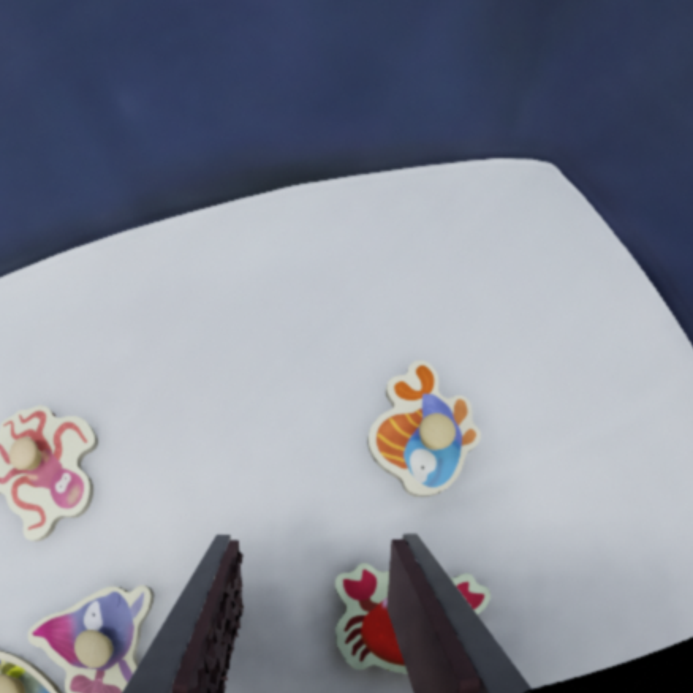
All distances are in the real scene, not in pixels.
Can you measure the spot at (431, 364) to the spot at (613, 426)? Tell me briefly.
Estimated: 3.5 in.
What is the depth separation between the spot at (54, 606) and the spot at (613, 426), the farther of the two? Tell me briefly.
The spot at (613, 426) sits 2.1 in further back.
I'm wondering how far the spot at (492, 293) is from the spot at (59, 415). Tell me briefly.
Somewhere around 8.0 in.
Which is the more faraway one, the spot at (492, 293) or the spot at (59, 415)? Tell me briefly.
The spot at (492, 293) is further away.
closer one? the spot at (401, 478) / the spot at (258, 331)
Tell me briefly.
the spot at (401, 478)
Compute the depth of the spot at (431, 364) in camera coordinates. Tell me briefly.
It's about 7.6 in away.
What is the true 3D distance from the spot at (401, 478) to the spot at (54, 606)? Tell me briefly.
About 5.5 in, straight-line.
